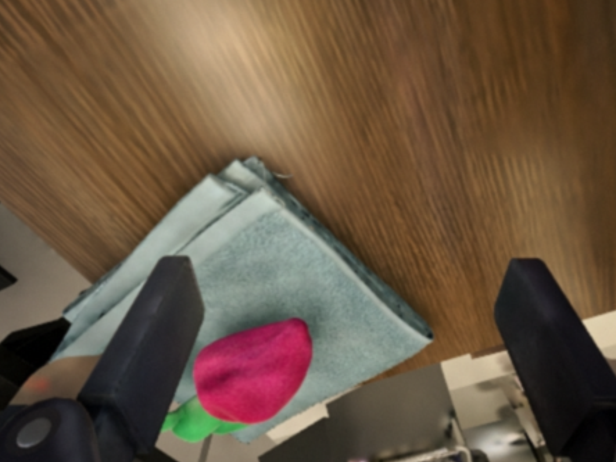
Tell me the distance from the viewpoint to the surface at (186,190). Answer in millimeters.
208mm.

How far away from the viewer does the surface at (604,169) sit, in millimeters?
The surface at (604,169) sits about 187mm away.

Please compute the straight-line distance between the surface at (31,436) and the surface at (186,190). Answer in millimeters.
Looks like 160mm.

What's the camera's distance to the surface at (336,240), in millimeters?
About 217mm from the camera.

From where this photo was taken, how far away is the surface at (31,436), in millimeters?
I'd say 58mm.

